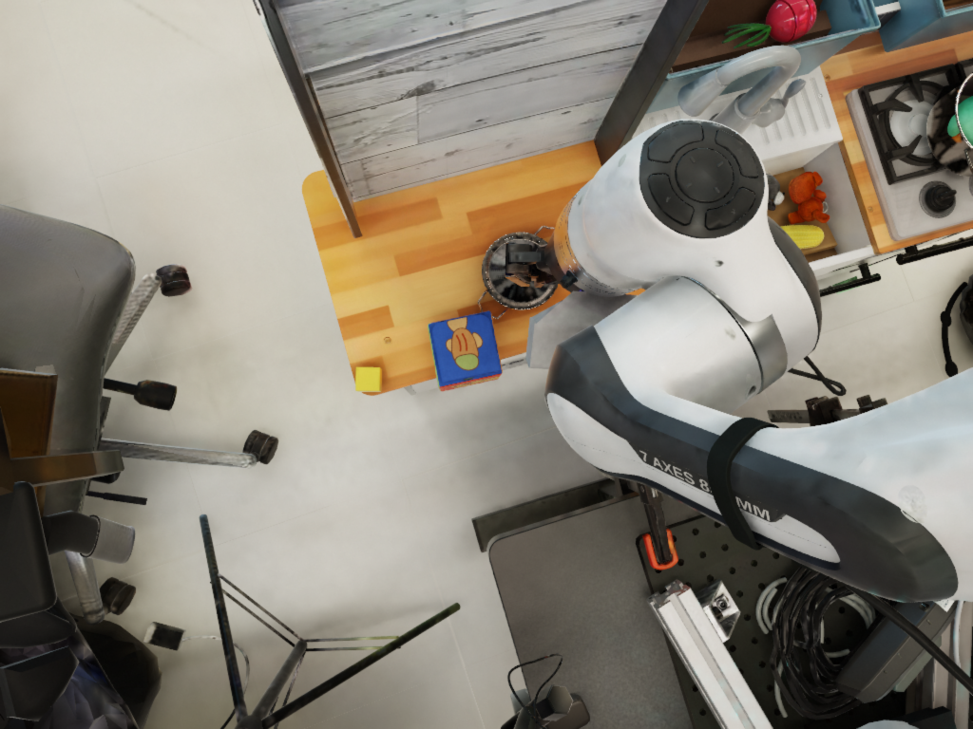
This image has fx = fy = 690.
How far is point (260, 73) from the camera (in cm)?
147.5
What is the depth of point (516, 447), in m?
1.448
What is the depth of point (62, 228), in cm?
93.3
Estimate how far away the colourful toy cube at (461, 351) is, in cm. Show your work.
Physical size: about 7.7 cm
Endpoints: (433, 357), (497, 344)
Apparent size = sqrt((497 - 433)^2 + (357 - 344)^2) = 65 px
Depth = focal length * physical size / apparent size = 690 * 7.7 / 65 = 81.7 cm
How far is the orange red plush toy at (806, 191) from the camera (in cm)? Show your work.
Physical size: about 7.2 cm
Endpoints: (806, 171), (808, 222)
Apparent size = sqrt((808 - 806)^2 + (222 - 171)^2) = 51 px
Depth = focal length * physical size / apparent size = 690 * 7.2 / 51 = 97.4 cm
